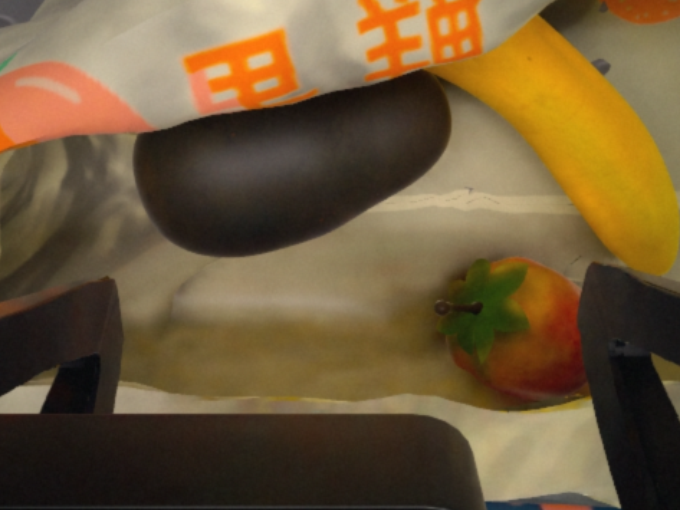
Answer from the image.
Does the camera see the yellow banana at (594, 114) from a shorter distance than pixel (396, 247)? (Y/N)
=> Y
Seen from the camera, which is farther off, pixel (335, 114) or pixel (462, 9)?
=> Pixel (335, 114)
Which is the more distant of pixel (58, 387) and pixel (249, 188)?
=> Pixel (249, 188)
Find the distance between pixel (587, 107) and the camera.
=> About 22.0 cm
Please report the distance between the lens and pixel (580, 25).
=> About 23.5 cm
